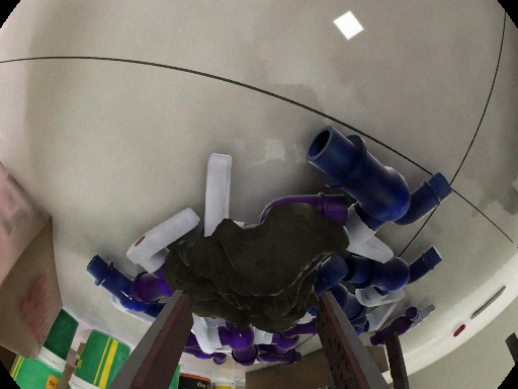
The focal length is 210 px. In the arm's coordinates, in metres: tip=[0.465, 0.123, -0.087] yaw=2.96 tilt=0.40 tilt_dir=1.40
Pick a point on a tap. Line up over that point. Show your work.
Tap: pixel (217, 178)
Going straight down, the gripper lands at: (252, 303)
Error right in the image ≈ -0.016 m
Error up in the image ≈ 0.052 m
Image right, in the arm's axes = (cos(yaw), sin(yaw)) = (cos(2.96), sin(2.96)) = (-0.984, 0.181)
Image up, in the arm's axes = (-sin(yaw), cos(yaw)) = (-0.181, -0.984)
Move = error right × image right + error up × image up = -0.016 × (-0.984, 0.181) + 0.052 × (-0.181, -0.984) = (0.006, -0.054) m
Goal = tip + move = (0.465, 0.123) + (0.006, -0.054) = (0.471, 0.069) m
Distance to move = √(0.006² + (-0.054)²) = 0.054 m
Lined up to begin with (within 0.02 m)? 0.054 ≥ 0.02, so no
